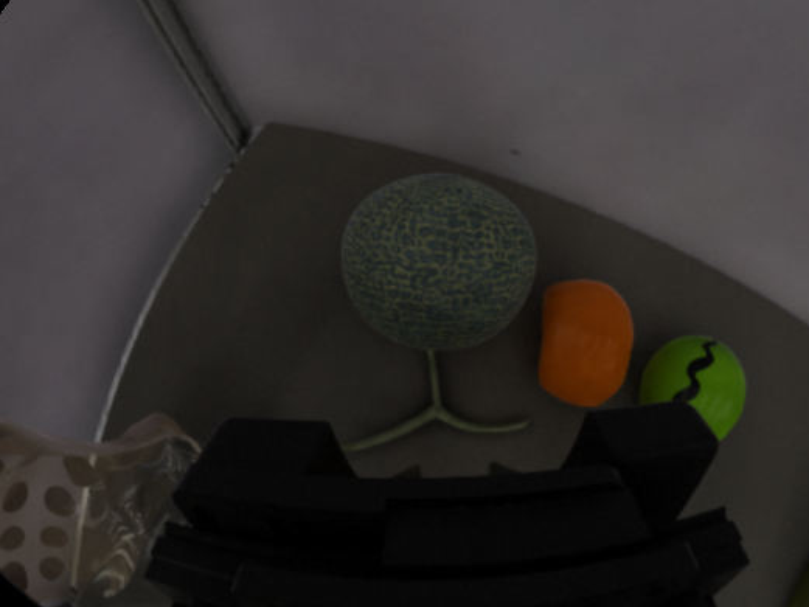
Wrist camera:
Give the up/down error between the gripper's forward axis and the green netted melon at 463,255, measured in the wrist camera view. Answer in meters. up: 0.075 m
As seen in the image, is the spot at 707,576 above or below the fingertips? below
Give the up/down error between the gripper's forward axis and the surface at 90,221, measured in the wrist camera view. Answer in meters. up: 0.107 m
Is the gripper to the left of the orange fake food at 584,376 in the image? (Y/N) Y
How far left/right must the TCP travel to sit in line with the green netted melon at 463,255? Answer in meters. right: 0.006 m
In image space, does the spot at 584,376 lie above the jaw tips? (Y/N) Y
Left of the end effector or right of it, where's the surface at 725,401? right
